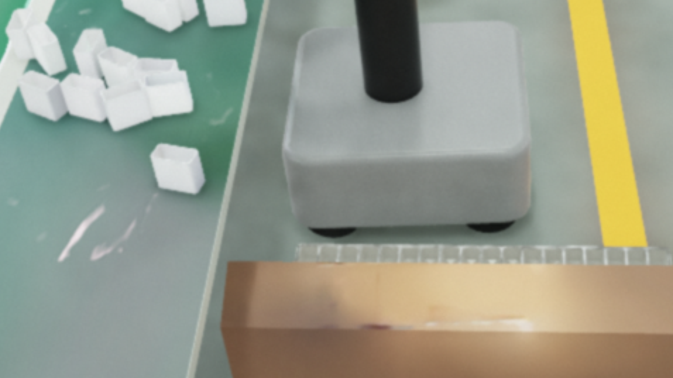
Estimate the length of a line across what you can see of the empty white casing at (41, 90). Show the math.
True size ≈ 7.4 cm
Edge pixels: (35, 72), (51, 119)
Apparent size = √((51 - 35)² + (119 - 72)²) = 50 px
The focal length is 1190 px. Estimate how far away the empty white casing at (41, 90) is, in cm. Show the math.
Distance = focal length × true size / apparent size = 1190 × 7.4 / 50 = 176.1 cm
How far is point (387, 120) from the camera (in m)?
2.51
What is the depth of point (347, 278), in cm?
198.9
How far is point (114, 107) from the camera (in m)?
1.69
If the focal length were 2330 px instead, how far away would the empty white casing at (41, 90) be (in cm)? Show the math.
Distance = focal length × true size / apparent size = 2330 × 7.4 / 50 = 344.8 cm
